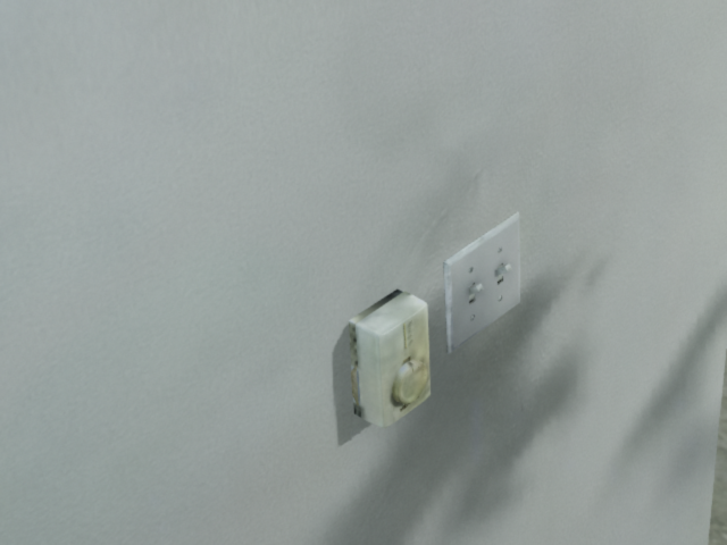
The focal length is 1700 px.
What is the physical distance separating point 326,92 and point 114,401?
1.050 ft

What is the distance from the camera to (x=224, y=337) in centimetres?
147.7

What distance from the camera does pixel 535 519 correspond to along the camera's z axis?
6.662 feet

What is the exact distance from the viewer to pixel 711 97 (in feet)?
6.496

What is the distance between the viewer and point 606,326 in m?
1.986

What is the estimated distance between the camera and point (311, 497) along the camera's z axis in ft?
5.451

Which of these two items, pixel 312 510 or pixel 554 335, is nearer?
pixel 312 510

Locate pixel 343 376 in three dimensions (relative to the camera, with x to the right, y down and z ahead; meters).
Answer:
(-0.019, 0.100, 1.629)

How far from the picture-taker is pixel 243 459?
5.112 feet

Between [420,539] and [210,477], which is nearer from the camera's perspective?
[210,477]

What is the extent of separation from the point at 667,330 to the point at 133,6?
41.11 inches

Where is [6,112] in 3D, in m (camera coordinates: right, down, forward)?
(-0.255, -0.114, 1.211)

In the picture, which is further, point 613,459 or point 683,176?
point 613,459

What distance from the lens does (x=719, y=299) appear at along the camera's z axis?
7.184ft

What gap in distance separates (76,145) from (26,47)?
3.82 inches

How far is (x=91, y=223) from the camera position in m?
1.311

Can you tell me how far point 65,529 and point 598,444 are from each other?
858mm
